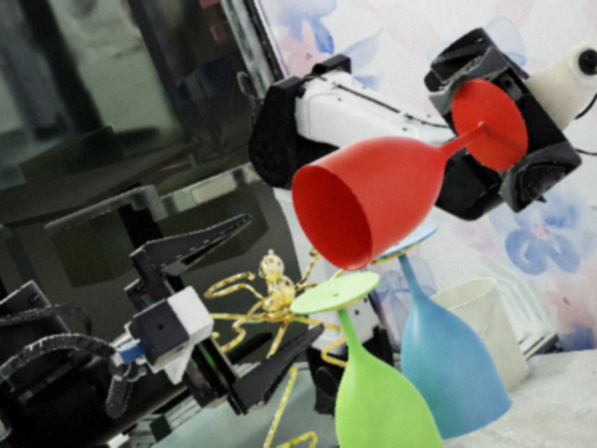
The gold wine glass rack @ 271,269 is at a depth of 4.2 ft.
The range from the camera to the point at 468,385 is 4.1 ft.
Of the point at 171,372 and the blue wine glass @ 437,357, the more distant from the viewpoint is the blue wine glass @ 437,357.
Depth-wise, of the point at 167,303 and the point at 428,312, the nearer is the point at 167,303.
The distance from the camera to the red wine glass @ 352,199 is 3.7 ft.
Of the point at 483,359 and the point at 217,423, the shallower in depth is the point at 483,359.
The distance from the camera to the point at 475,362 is 4.1 ft.
